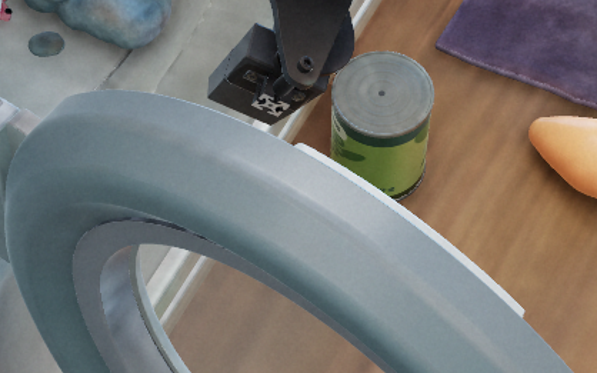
> If I'm looking through this camera, how far away is the blue grey plush mouse @ column 113, row 5? Tell me briefly.
The camera is 26.6 inches from the blue grey plush mouse @ column 113, row 5.
> What distance separates the spot at column 39, row 249 from the camera? Tell me briefly.
It's about 19.5 inches away.
> For the spot at column 426, row 325 and the spot at column 307, row 139, which is farther from the camera? Tell me briefly.
The spot at column 307, row 139 sits farther back.
> Depth reading at the spot at column 376, row 336? Tell me briefly.
About 15.2 inches.
> camera to the spot at column 447, row 17 distance pls
Tell me briefly.
Roughly 32.4 inches from the viewpoint.
